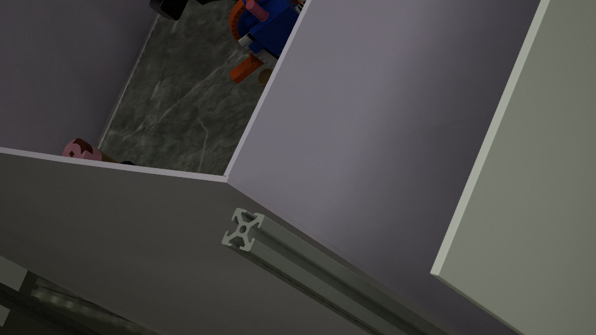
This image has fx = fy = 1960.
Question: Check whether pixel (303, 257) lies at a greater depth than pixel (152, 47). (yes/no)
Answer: no

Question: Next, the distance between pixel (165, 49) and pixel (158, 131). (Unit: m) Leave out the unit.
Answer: 0.14

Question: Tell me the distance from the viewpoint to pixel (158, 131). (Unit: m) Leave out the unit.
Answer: 2.92

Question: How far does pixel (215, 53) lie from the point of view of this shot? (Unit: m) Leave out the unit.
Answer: 2.92

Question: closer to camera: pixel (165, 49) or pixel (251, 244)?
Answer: pixel (251, 244)

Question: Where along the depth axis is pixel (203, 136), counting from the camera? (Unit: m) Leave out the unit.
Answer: 2.87

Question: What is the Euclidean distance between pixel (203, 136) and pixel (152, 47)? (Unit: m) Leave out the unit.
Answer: 0.21

